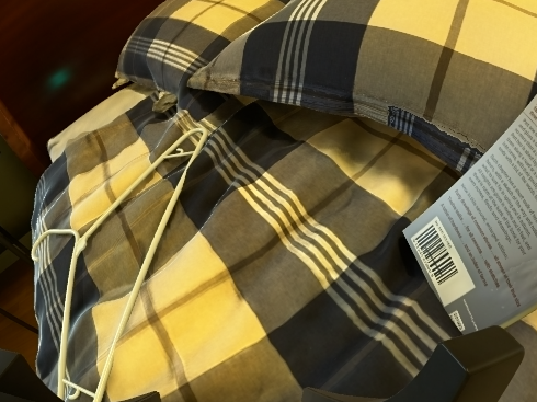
Input: Determine the left-right offset of the white hanger located at (127, 312) from the fingertips. Use millimeters. Just the number. Count left as positive.
Output: +93
Input: distance gripper fingertips→the surface at (354, 8) in millimeters? Just the number.
Output: 324
Input: Tell me the along-axis distance from the gripper's tips to the white hanger located at (127, 312). Use millimeters. Just the number.
Output: 126
